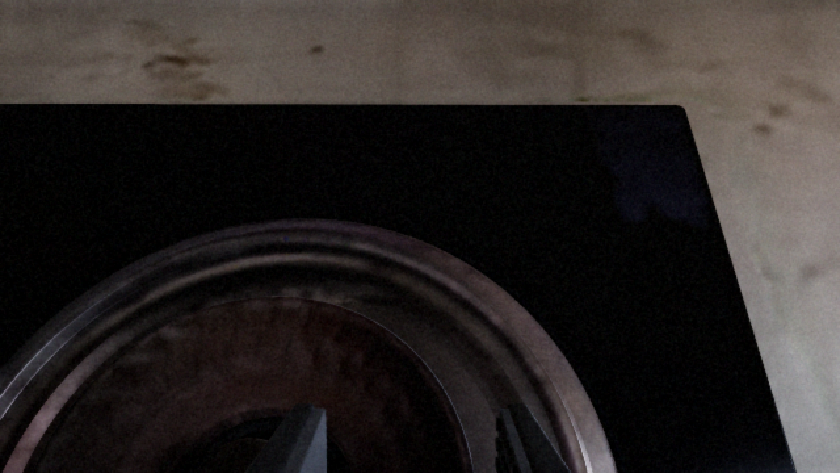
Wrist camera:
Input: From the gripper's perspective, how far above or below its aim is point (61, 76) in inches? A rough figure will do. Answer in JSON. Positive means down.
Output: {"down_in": -4}
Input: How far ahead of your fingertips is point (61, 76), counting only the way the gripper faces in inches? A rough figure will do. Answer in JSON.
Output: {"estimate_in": 6}
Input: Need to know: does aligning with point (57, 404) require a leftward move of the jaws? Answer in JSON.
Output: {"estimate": true}
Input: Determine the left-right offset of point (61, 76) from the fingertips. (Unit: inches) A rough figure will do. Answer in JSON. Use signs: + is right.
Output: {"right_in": -7}
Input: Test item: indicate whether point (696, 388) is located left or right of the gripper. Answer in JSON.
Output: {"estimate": "right"}
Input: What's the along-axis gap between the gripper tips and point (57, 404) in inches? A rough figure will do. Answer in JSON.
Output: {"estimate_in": 2}
